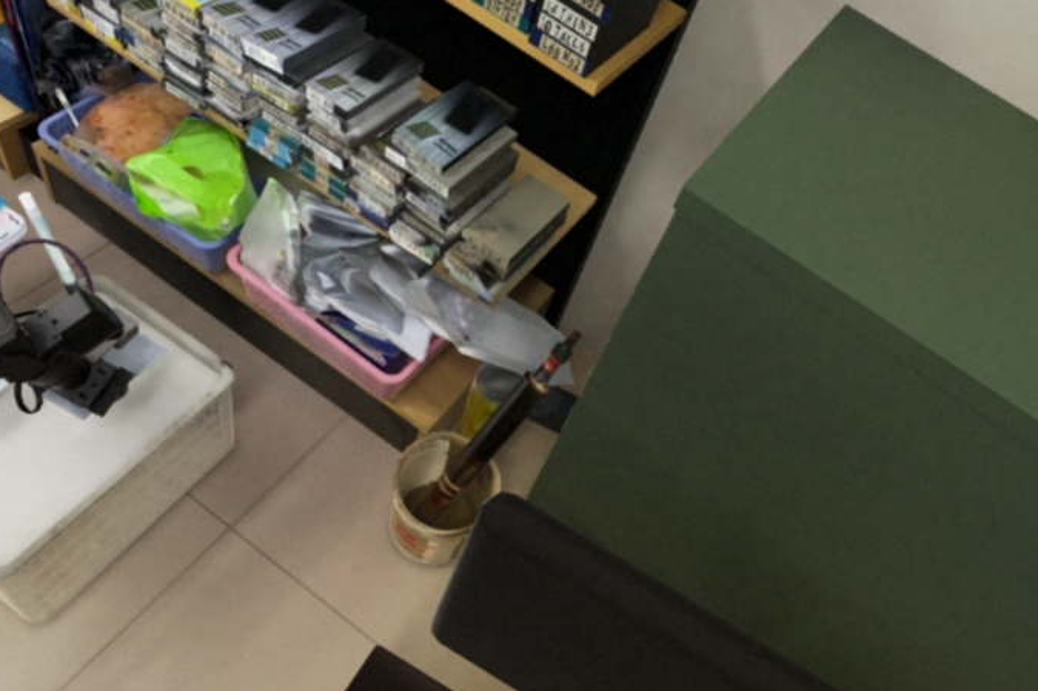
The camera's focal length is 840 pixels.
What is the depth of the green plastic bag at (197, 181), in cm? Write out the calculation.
Actual size ≈ 18.9 cm
Edges: (152, 216), (241, 149)
Size in pixels = √((241 - 152)² + (216 - 149)²) = 111 px
Depth = focal length · actual size / size in pixels = 840 · 18.9 / 111 = 143.0 cm
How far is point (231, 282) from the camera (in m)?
1.529
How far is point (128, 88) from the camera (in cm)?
157.2
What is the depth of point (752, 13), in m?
1.191
